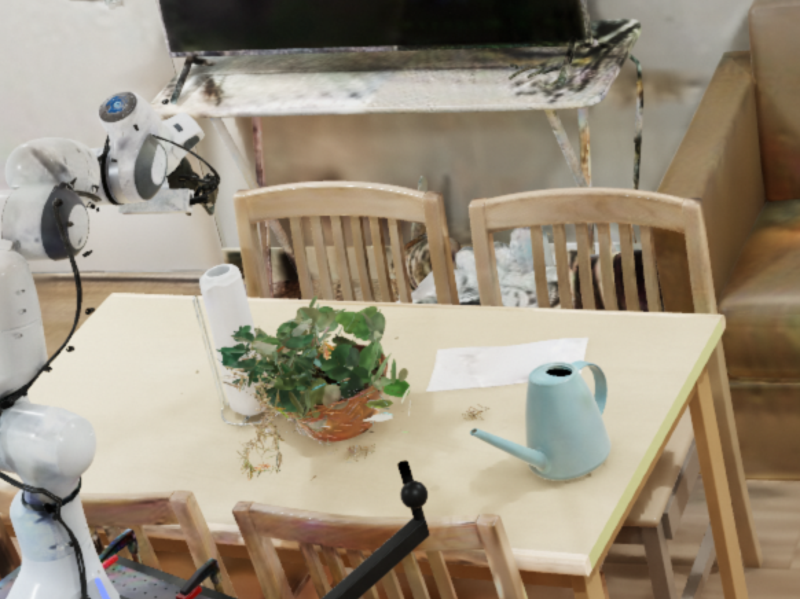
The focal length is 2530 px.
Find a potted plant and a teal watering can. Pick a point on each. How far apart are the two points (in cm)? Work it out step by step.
Potted plant: pixel (330, 388), depth ≈ 440.1 cm
Teal watering can: pixel (561, 405), depth ≈ 415.7 cm
Offset in the image plane ≈ 37.7 cm
Depth offset = 440.1 - 415.7 = 24.4 cm
Total distance = √(offset in the image plane² + depth offset²) = √(37.7² + 24.4²) = 44.9 cm
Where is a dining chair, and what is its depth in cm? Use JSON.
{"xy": [558, 205], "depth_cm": 490.6}
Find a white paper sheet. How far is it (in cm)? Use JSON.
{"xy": [499, 359], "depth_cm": 459.9}
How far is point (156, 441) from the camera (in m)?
4.615
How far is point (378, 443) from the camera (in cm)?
444.1
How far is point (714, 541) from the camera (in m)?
4.703
